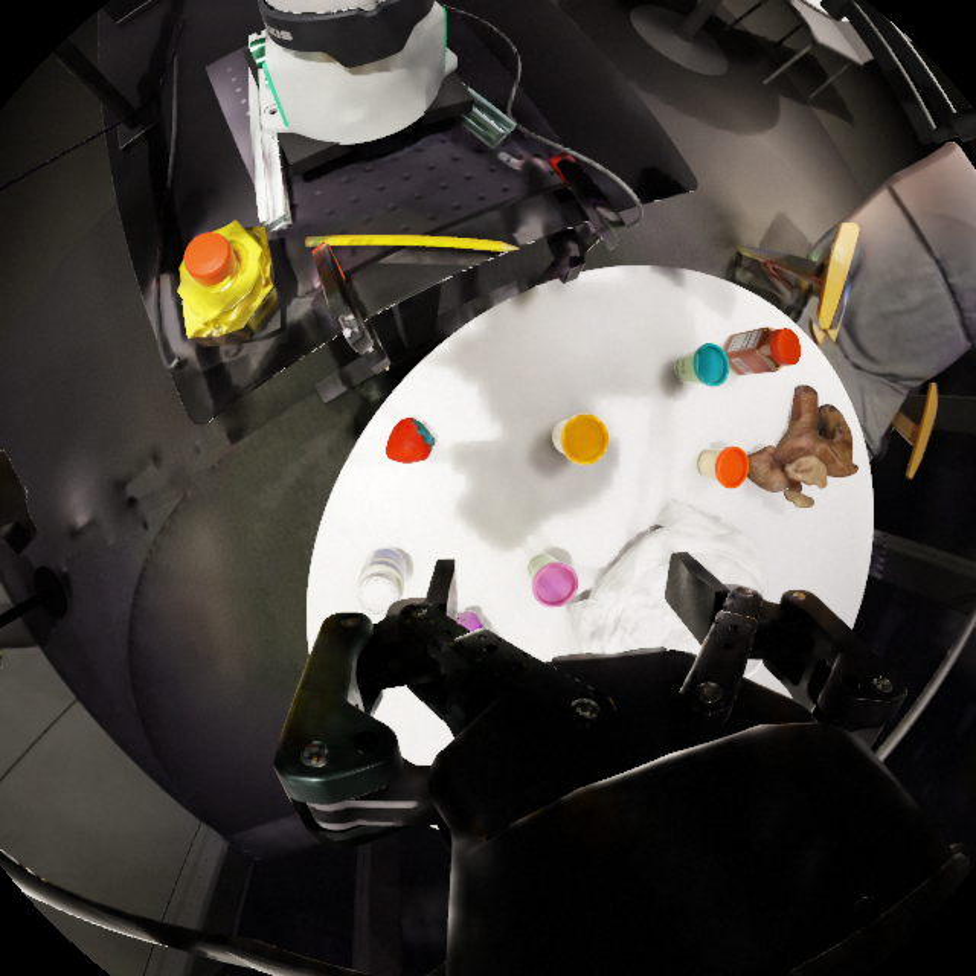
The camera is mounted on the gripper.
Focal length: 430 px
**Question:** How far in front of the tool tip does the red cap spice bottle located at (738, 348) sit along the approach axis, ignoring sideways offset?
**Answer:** Roughly 31.0 centimetres

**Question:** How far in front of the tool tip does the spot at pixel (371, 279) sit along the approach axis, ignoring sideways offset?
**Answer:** Roughly 21.3 centimetres

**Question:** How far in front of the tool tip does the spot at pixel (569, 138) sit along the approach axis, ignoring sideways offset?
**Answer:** Roughly 25.7 centimetres

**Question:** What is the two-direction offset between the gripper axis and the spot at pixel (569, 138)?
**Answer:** 5.8 centimetres right; 34.4 centimetres up

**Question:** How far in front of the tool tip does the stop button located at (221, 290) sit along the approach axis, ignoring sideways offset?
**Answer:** Roughly 11.6 centimetres

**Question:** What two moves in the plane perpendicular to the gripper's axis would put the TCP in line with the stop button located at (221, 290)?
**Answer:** 22.2 centimetres left; 15.1 centimetres up

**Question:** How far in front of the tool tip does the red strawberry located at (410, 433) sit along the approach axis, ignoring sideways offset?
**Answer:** Roughly 24.2 centimetres

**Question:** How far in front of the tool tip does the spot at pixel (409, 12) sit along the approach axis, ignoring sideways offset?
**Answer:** Roughly 5.7 centimetres

